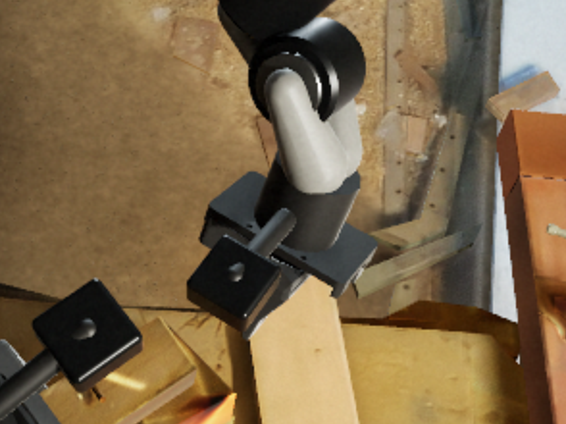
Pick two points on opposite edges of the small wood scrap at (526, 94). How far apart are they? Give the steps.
Physical span ≈ 13.2 cm
Opposite edges: (491, 112), (554, 82)
Apparent span = √((554 − 491)² + (112 − 82)²) = 70 px
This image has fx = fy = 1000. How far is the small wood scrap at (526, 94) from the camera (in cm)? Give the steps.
Distance from the camera = focal length × physical span / apparent span = 1000 × 13.2 / 70 = 188.6 cm
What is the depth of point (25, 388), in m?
0.494
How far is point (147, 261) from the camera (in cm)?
173.3
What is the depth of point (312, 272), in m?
0.621
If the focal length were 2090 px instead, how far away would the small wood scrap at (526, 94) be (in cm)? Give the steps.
Distance from the camera = focal length × physical span / apparent span = 2090 × 13.2 / 70 = 394.1 cm
